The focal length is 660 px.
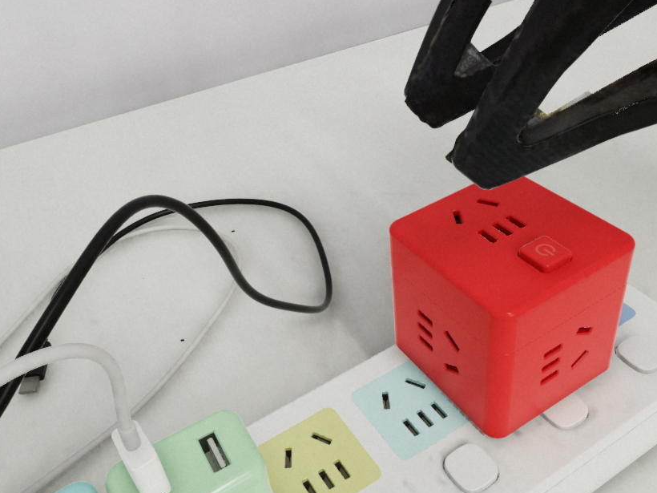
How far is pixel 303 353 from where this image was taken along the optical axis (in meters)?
0.308

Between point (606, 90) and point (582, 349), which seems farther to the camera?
point (582, 349)

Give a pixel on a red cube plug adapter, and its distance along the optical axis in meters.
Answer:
(501, 288), 0.205 meters

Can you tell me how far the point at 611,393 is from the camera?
0.245 metres

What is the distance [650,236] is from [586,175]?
0.060 meters

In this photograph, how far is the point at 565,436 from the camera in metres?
0.233

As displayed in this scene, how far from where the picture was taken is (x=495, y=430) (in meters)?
0.230

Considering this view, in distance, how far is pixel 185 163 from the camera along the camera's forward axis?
44.4 cm

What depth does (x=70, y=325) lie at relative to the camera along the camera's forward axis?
334mm

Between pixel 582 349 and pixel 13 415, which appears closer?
pixel 582 349

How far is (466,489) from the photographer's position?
0.220 meters

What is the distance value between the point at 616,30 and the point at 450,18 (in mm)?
447

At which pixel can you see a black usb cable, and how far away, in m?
[56, 309], 0.145 m

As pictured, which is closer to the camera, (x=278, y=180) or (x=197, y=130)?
(x=278, y=180)

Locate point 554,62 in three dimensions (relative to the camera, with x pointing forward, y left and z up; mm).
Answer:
(140, -48, 39)

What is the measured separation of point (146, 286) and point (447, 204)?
18.3 cm

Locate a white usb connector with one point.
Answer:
[140,462]

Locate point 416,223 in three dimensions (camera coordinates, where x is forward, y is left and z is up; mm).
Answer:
(234, -31, 8)

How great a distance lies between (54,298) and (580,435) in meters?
0.178

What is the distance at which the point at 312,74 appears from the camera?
0.532 metres
